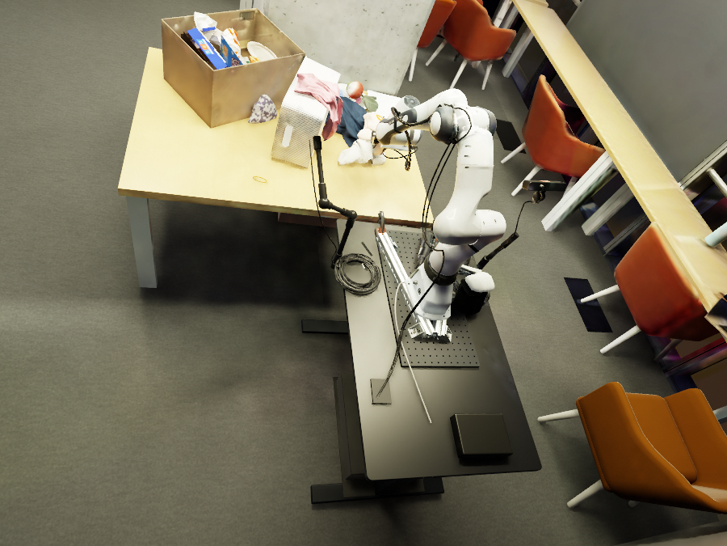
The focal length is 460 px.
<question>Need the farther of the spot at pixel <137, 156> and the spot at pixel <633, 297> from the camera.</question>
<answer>spot at pixel <633, 297></answer>
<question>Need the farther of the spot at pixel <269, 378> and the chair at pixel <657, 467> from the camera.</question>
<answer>spot at pixel <269, 378></answer>
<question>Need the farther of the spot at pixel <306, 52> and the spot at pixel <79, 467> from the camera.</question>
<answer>spot at pixel <306, 52></answer>
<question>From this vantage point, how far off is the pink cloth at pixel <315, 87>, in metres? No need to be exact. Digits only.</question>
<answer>1.8</answer>
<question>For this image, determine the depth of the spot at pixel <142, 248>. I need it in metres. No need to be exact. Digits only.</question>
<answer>2.0</answer>
